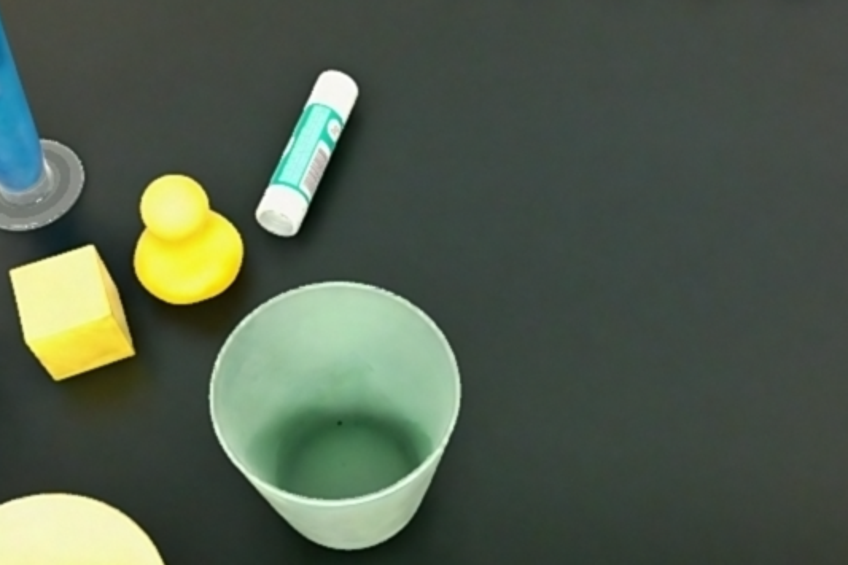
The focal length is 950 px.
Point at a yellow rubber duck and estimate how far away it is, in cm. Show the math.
Position in the image: (178, 257)
Edges: (188, 177), (188, 303)
Apparent size = 303 - 177 = 126 px
Physical size ~ 5.1 cm
Depth = focal length * physical size / apparent size = 950 * 5.1 / 126 = 38.5 cm
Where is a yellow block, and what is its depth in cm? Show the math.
Position in the image: (62, 295)
Edges: (52, 256), (88, 370)
Apparent size = sqrt((88 - 52)**2 + (370 - 256)**2) = 120 px
Physical size ~ 4.8 cm
Depth = focal length * physical size / apparent size = 950 * 4.8 / 120 = 38.0 cm
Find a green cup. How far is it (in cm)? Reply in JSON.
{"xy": [336, 382], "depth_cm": 35.6}
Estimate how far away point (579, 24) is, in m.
0.47
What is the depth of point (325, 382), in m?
0.35
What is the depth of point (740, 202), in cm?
41.5
